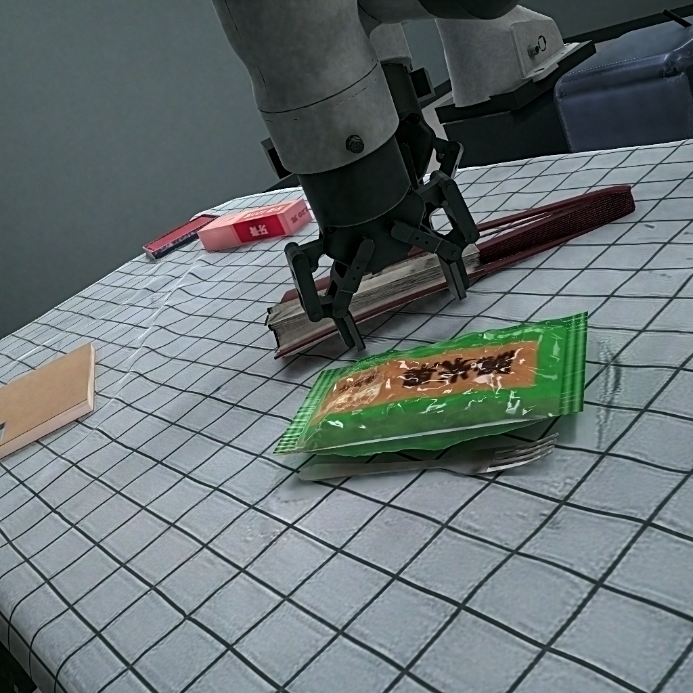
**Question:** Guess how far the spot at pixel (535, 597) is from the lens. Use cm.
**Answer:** 35.3 centimeters

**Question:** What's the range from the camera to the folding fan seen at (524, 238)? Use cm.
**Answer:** 68.0 centimeters

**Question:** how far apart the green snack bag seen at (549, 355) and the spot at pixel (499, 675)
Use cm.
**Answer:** 21.6 centimeters

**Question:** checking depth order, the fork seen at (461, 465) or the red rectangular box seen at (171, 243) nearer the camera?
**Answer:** the fork

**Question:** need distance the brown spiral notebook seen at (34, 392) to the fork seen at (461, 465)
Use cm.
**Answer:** 59.4 centimeters

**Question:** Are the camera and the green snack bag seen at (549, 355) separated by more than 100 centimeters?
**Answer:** no

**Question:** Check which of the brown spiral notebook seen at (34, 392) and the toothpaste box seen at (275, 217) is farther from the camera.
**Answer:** the toothpaste box

